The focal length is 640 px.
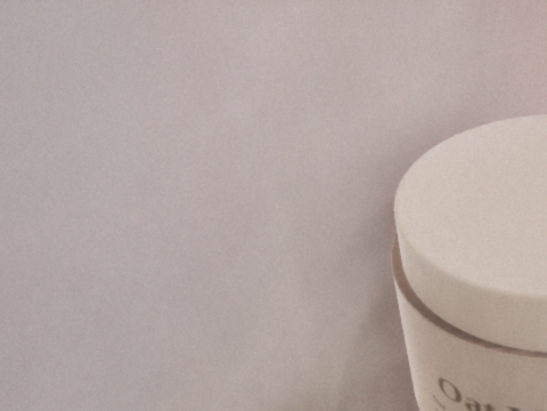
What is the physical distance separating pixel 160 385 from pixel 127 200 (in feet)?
0.141

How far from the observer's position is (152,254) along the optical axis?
125 mm

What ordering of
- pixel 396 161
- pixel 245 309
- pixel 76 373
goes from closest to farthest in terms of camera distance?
pixel 76 373 < pixel 245 309 < pixel 396 161

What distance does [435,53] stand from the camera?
165 mm

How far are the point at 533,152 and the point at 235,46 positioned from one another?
0.219 ft

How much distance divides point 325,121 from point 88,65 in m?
0.058

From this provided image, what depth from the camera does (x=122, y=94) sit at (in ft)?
0.365

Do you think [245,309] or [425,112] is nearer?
[245,309]

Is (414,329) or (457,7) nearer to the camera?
(414,329)

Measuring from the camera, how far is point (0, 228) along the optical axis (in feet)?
0.343

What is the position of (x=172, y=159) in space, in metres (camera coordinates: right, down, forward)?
(-0.019, -0.009, 0.122)

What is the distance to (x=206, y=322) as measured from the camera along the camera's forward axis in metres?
0.140

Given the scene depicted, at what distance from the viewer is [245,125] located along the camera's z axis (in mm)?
131

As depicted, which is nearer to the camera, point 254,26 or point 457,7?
point 254,26

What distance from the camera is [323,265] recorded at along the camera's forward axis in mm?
160

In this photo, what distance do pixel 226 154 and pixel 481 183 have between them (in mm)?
53

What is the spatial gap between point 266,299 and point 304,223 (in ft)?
0.066

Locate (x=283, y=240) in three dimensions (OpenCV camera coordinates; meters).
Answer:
(0.002, 0.008, 0.148)

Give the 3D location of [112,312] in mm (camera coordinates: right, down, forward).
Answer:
(-31, 20, 123)

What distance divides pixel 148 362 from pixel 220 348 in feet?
0.061

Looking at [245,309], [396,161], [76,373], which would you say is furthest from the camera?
[396,161]

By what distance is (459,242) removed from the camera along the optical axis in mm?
118

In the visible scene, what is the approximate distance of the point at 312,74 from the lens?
139 millimetres
